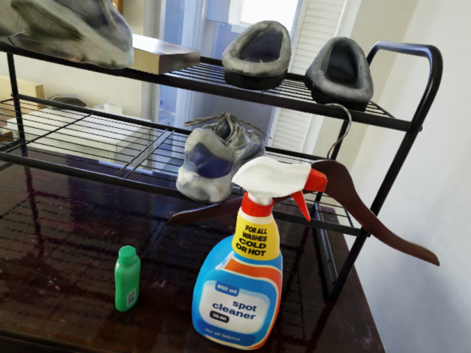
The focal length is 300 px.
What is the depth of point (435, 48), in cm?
37.0
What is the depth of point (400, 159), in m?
0.400
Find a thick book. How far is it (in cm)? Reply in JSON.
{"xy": [158, 54], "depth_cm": 36.9}
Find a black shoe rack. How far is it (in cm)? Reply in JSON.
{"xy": [219, 90], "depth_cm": 39.0}
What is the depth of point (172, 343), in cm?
40.1
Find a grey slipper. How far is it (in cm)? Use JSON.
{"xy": [252, 51], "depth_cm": 58.2}
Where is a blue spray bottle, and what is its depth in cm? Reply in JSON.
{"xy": [224, 309], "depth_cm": 37.4}
